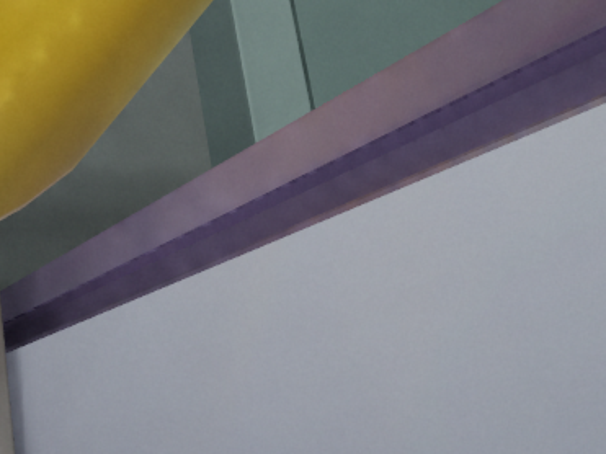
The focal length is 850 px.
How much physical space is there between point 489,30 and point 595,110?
0.095 feet

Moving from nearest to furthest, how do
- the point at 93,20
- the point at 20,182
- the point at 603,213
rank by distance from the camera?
the point at 603,213
the point at 93,20
the point at 20,182

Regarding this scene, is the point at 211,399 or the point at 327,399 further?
the point at 211,399

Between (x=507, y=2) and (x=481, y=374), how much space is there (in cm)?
5.2

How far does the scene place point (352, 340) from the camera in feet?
0.432

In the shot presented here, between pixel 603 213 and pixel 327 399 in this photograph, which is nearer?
pixel 603 213

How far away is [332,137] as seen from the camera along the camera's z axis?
0.491 ft

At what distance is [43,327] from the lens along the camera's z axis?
0.271 m

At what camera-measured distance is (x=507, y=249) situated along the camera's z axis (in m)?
0.109

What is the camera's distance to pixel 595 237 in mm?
100

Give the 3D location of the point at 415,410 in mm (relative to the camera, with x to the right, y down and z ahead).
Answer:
(16, 26, 122)

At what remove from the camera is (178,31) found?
0.159 metres

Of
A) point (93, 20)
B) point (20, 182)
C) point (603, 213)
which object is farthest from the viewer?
point (20, 182)

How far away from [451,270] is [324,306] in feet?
0.089

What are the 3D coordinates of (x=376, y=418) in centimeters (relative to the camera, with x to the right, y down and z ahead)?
(1.1, 2.8, 12.8)

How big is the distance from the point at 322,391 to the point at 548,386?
4.2 centimetres

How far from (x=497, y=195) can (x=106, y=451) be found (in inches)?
4.85

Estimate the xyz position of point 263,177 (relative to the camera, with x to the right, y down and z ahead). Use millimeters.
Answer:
(-8, -10, 165)

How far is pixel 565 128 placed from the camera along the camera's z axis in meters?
0.102

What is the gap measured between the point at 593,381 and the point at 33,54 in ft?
0.293

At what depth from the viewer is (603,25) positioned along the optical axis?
110 millimetres

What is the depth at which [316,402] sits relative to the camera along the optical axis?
0.139m

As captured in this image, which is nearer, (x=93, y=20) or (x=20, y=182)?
(x=93, y=20)
